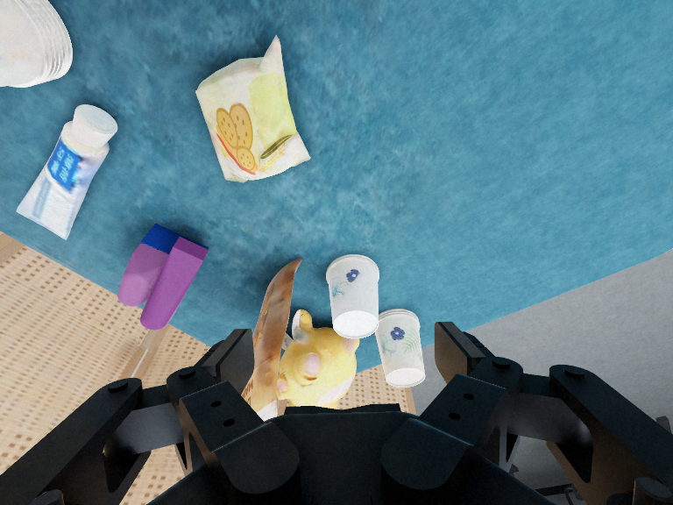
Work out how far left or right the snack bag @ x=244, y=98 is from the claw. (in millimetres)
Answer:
83 mm to the left
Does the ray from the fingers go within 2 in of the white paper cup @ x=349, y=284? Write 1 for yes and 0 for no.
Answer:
1
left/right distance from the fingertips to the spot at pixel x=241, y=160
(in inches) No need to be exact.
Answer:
4 in to the left
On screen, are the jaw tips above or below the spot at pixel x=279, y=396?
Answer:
above
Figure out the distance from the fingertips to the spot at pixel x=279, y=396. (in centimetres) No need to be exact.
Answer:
about 31 cm
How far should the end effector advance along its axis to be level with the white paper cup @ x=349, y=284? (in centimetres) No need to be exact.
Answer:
about 22 cm
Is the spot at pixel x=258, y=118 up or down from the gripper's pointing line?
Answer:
up
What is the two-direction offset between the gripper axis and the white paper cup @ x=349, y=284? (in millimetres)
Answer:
8 mm to the right, 29 mm down
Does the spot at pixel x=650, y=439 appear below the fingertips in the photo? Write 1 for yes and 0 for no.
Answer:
1
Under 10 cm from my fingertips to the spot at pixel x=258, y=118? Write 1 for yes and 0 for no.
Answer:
0
